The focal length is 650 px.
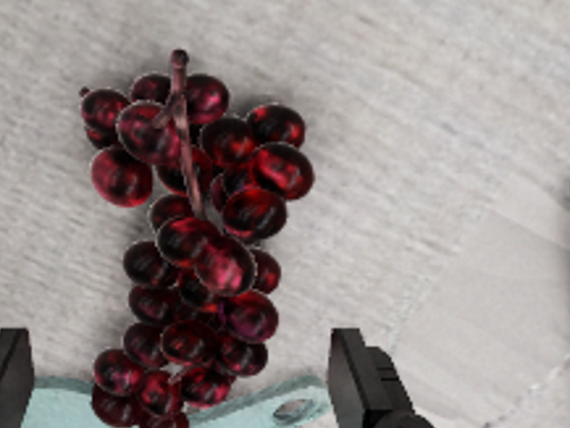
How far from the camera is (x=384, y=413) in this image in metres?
0.15

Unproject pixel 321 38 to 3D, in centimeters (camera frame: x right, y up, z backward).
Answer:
(1.0, 5.7, -21.7)

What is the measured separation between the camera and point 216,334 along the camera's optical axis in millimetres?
229

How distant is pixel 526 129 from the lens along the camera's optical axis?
23.9 cm

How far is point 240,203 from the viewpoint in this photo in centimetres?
19.8

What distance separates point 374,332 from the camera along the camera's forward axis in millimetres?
266

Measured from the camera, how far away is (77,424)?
0.841ft

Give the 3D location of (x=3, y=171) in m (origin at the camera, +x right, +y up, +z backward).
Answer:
(-0.102, 0.015, -0.220)

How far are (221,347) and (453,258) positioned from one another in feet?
0.31

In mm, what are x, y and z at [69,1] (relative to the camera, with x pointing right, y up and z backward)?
(-70, 68, -202)

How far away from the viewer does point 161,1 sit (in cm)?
20.5

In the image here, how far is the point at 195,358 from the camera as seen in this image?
0.22 meters

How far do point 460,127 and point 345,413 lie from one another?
115mm

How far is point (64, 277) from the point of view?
23.9cm

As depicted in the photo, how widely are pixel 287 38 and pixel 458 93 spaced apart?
6.1 cm
